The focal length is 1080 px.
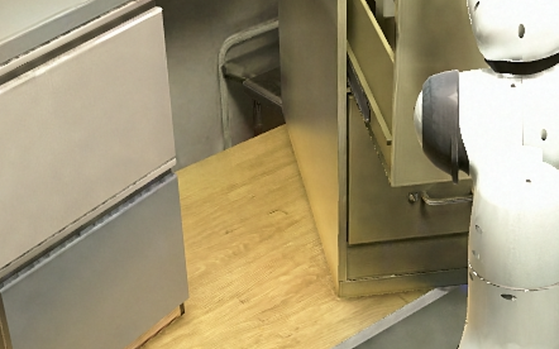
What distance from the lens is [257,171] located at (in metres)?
2.353

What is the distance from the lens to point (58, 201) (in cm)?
158.1

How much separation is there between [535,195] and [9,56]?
0.724m

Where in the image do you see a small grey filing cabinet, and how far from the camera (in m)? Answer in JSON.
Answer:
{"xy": [55, 237], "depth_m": 1.601}

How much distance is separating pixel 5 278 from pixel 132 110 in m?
0.316

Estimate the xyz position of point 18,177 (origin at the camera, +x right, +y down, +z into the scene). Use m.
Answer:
(-0.368, 0.005, 1.498)

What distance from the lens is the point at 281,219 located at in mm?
2203

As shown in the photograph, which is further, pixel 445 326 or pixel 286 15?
pixel 286 15

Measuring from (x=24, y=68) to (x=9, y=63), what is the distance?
0.143 feet

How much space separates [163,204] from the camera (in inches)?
70.26

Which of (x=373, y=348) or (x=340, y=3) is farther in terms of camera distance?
(x=373, y=348)

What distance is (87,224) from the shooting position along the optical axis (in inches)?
65.82

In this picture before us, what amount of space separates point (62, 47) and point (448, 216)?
2.531 feet

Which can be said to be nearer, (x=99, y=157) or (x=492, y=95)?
(x=492, y=95)

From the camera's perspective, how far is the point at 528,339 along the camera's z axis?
3.679 feet

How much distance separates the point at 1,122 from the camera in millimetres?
1439

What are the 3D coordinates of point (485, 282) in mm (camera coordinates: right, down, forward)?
(209, 110, 1115)

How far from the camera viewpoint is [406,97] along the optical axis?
1.428 meters
